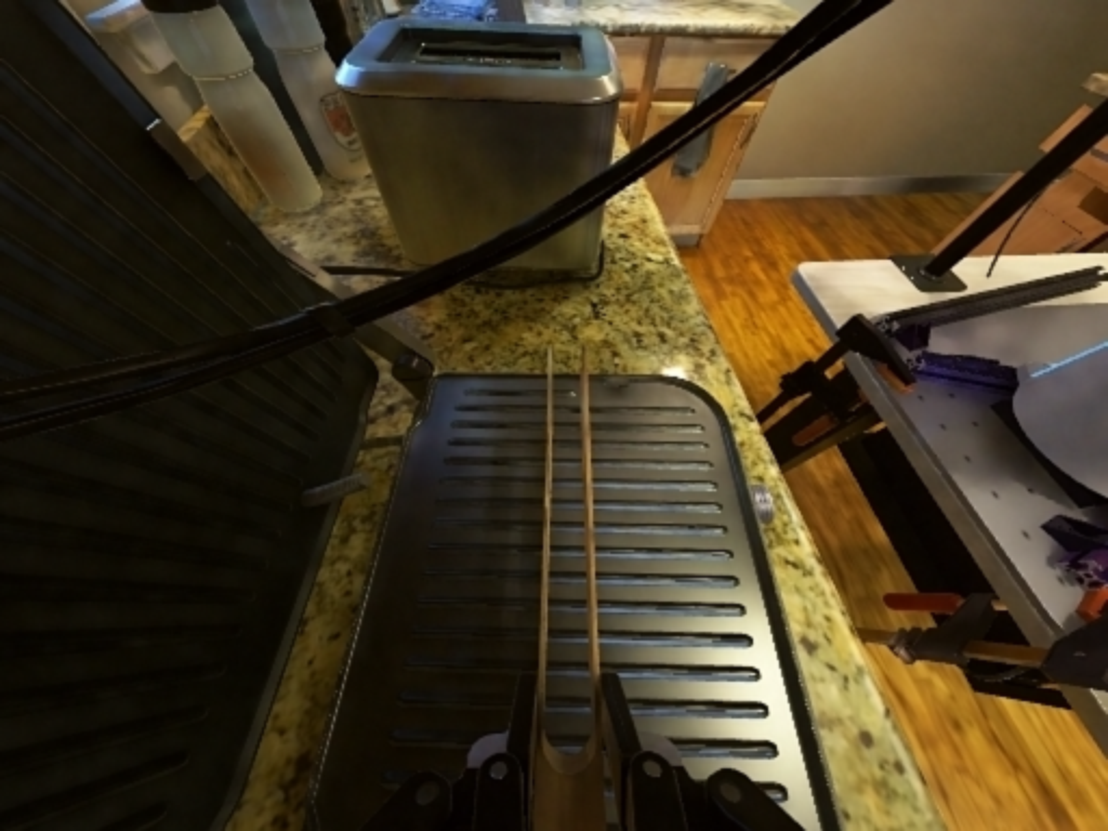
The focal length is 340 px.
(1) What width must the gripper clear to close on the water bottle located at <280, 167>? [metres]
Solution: I'd say 0.070 metres.
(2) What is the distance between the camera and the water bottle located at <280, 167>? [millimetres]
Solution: Somewhere near 462 millimetres.
